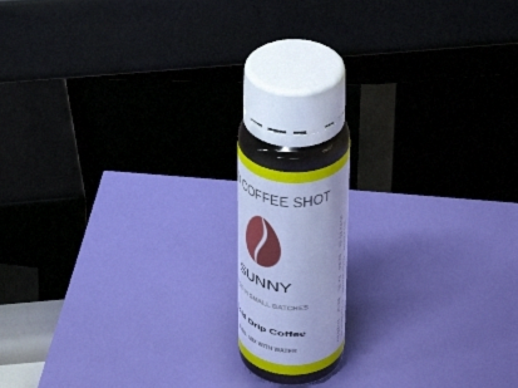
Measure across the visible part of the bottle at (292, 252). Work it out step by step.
Physical size ≈ 2.3 cm
Edge pixels: (238, 252), (347, 252)
Apparent size = 347 - 238 = 109 px
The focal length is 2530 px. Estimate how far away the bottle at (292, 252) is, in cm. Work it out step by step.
Depth = focal length · physical size / apparent size = 2530 · 2.3 / 109 = 53.4 cm
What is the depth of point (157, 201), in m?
0.62
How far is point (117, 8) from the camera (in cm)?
63.0
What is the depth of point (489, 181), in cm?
73.8
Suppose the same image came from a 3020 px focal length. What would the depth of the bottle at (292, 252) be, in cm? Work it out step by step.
Depth = focal length · physical size / apparent size = 3020 · 2.3 / 109 = 63.7 cm
